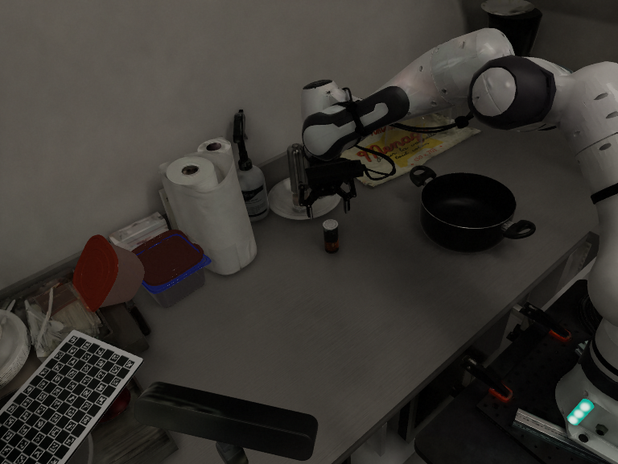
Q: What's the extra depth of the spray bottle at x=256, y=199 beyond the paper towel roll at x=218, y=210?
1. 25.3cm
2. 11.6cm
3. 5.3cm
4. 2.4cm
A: 1. 25.3cm
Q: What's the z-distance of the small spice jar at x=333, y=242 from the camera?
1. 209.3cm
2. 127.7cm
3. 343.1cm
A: 2. 127.7cm
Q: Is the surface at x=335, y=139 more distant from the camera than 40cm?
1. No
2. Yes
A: 2. Yes
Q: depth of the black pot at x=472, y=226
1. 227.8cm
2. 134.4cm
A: 2. 134.4cm
